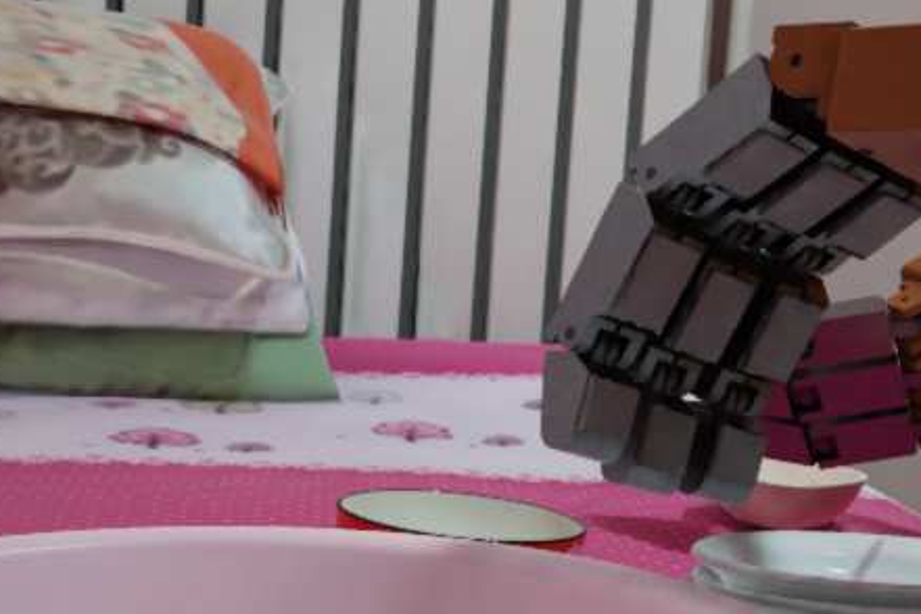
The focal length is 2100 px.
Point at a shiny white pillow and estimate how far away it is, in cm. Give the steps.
Location: (138, 180)
Endpoints: (106, 246), (123, 119)
Span in pixels = sqrt((123 - 106)^2 + (246 - 119)^2) = 128 px
Actual span: about 10.9 cm
Depth = focal length * actual span / span in pixels = 2100 * 10.9 / 128 = 178.8 cm
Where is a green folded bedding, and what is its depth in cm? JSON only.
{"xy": [251, 362], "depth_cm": 183.7}
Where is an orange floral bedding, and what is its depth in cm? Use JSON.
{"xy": [59, 49], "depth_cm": 183.4}
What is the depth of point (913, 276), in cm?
133.0
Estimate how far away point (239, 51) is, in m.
2.059
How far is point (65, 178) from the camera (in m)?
1.709
